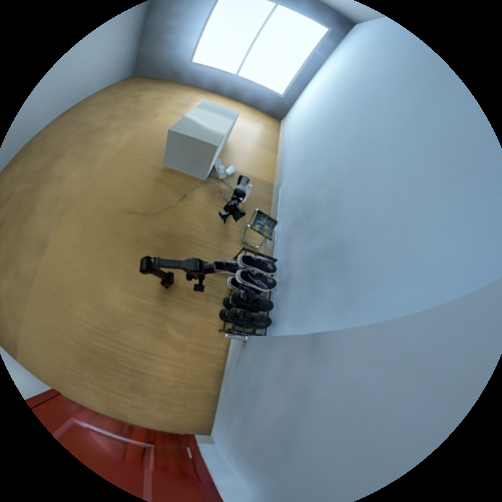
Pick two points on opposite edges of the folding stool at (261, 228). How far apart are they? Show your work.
Real size ≈ 29.3 cm
Edge pixels: (253, 247), (267, 215)
Size in the image = √((267 - 253)² + (247 - 215)²) = 35 px
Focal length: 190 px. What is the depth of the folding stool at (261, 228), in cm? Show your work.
Distance = focal length · real size / size in the image = 190 · 29.3 / 35 = 159.1 cm
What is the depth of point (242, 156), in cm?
204.3
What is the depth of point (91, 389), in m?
0.638
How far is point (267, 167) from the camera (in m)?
2.142
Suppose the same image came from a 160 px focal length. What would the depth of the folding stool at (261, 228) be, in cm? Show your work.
Distance = focal length · real size / size in the image = 160 · 29.3 / 35 = 133.9 cm
